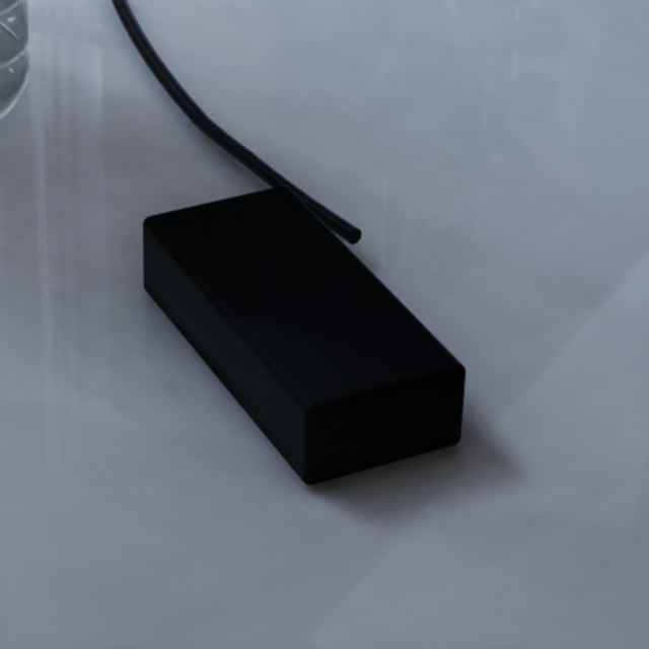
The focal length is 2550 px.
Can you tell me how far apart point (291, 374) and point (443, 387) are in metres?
0.05

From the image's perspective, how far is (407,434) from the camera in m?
0.78

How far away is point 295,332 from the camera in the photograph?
0.79 m

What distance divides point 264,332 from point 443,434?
64mm

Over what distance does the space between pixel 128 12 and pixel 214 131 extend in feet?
0.35

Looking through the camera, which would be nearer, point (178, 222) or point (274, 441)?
point (274, 441)

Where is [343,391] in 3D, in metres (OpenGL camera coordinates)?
(0.006, -0.020, -0.763)

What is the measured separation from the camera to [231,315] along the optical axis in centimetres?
79.8

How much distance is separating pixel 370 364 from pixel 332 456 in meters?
0.03

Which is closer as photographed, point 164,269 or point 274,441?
point 274,441

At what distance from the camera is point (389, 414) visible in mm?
771

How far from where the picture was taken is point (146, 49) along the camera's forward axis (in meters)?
1.00

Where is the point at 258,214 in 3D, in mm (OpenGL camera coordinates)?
(-22, 37, -851)

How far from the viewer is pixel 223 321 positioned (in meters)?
0.80

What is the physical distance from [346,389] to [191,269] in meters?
0.08

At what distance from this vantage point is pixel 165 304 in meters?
0.85

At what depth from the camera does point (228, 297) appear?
0.81 metres

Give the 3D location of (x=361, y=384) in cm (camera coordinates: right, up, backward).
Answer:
(1.1, -1.8, -76.7)

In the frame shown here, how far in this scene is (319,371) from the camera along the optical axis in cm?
77.2

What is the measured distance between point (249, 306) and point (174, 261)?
40mm

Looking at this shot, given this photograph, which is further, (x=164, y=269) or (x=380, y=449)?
(x=164, y=269)
